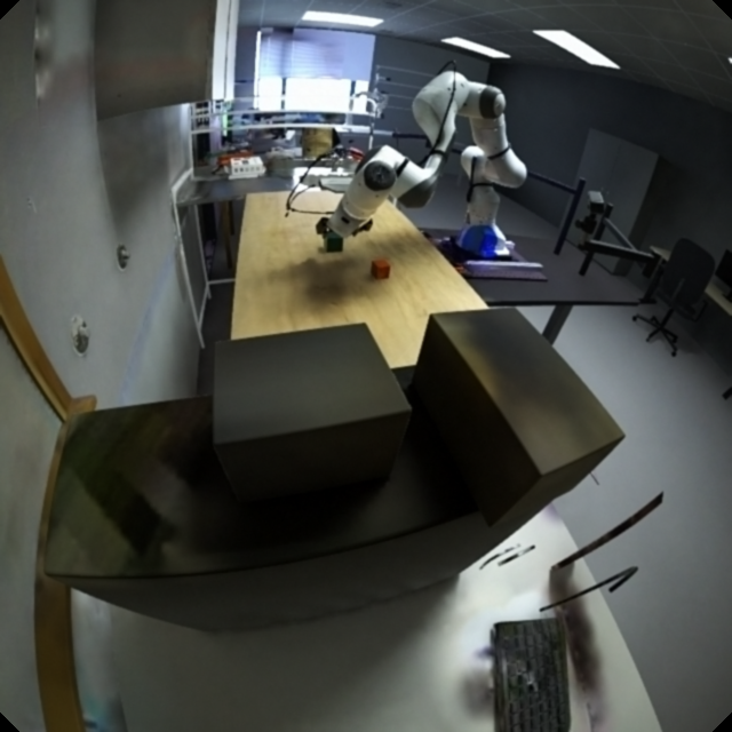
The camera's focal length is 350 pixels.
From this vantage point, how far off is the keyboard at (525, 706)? 321 mm
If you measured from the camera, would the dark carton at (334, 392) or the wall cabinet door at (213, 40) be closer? the dark carton
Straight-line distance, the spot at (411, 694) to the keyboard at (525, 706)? 194 mm
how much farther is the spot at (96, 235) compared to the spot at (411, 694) 253 mm
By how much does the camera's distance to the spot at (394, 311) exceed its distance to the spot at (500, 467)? 623 mm
